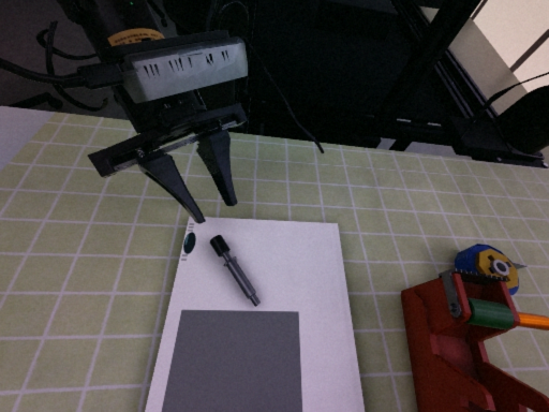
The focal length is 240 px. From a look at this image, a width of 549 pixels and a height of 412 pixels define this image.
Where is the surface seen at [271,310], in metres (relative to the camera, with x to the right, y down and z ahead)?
(-0.003, 0.106, 0.240)

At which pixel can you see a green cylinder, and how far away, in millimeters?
(489, 318), 201 millimeters

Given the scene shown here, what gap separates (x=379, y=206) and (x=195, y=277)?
0.269 m

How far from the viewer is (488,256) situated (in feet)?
0.959

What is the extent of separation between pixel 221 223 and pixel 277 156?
14.9cm

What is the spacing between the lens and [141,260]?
262 millimetres

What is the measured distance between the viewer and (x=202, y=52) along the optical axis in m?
0.151

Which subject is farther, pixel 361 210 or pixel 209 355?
pixel 361 210

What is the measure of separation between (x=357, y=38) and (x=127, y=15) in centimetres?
73.9

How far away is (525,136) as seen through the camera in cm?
42.8

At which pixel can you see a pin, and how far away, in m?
[524,320], 0.207 m

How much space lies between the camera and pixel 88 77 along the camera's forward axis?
129 millimetres

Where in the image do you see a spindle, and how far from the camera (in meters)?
[221, 248], 0.250 meters

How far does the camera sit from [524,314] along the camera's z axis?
21.0 centimetres

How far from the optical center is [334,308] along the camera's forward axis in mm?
248

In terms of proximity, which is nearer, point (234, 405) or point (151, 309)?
point (234, 405)

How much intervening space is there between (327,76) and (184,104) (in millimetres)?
496

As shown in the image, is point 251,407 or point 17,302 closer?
point 251,407

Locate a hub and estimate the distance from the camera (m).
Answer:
(501, 265), 0.282 m

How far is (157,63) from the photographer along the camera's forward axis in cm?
13.9

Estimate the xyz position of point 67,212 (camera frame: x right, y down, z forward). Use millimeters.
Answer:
(-244, 8, 277)

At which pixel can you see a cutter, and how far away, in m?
[464,275], 0.222 m

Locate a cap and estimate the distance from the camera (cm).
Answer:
(481, 260), 28.3 cm
